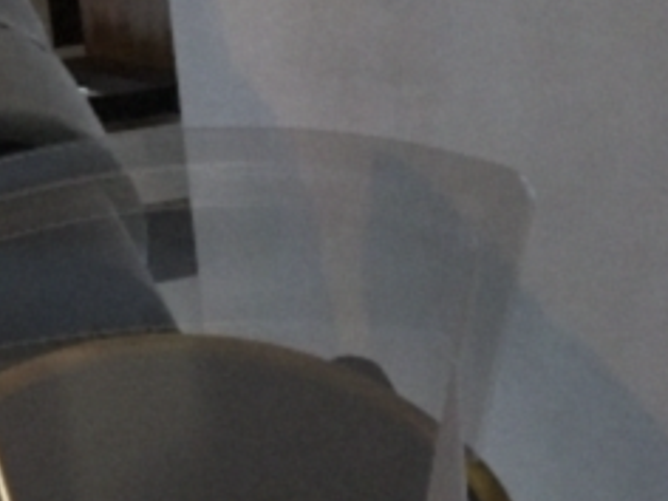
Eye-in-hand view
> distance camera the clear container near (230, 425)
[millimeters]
Looks like 117 mm.
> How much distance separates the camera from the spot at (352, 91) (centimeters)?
Depth: 46.1 cm.
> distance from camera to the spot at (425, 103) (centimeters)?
Maybe 41.1 cm.
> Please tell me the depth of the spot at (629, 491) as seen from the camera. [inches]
The spot at (629, 491) sits about 13.8 in away.
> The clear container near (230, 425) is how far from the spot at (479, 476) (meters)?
Roughly 0.036 m.
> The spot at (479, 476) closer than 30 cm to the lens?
Yes.
